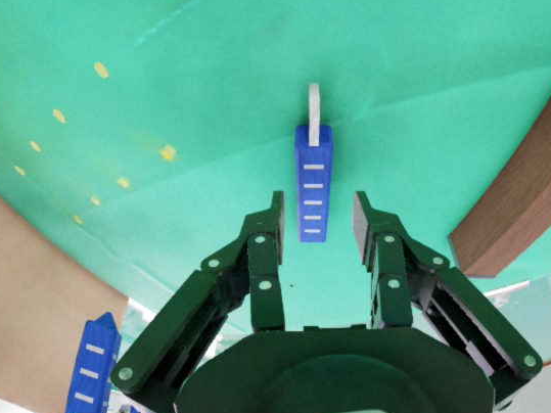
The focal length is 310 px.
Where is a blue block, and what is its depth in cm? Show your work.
Pixel: (309, 161)
Edges: (295, 162), (331, 162)
Apparent span = 331 − 295 = 36 px
Actual span ≈ 2.0 cm
Depth = focal length × actual span ÷ apparent span = 310 × 2.0 ÷ 36 = 17.2 cm
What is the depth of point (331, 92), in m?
0.16
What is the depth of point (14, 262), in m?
0.24
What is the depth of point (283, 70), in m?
0.15
